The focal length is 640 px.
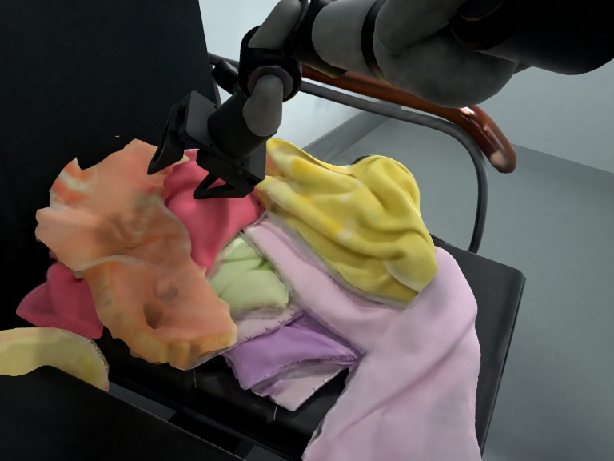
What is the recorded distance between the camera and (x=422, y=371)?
591 mm

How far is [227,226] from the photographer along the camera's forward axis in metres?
0.69

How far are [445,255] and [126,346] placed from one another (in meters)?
0.34

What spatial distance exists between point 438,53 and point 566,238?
1985mm

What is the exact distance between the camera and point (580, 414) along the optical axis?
1.34m

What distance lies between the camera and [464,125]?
0.90m

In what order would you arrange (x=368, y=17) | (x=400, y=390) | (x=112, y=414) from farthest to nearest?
(x=400, y=390) > (x=112, y=414) > (x=368, y=17)

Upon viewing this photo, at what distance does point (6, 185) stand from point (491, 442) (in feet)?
3.22

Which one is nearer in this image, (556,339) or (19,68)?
(19,68)

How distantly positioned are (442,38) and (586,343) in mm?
1456

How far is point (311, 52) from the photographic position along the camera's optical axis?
543 mm

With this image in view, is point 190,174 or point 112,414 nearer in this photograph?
point 112,414

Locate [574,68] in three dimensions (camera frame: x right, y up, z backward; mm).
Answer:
(129, 78, -308)

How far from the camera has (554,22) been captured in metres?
0.27

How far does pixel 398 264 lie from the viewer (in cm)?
63.7

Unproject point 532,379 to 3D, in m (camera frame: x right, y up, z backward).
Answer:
(0.504, -0.333, -1.423)

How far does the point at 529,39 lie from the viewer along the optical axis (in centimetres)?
28.3
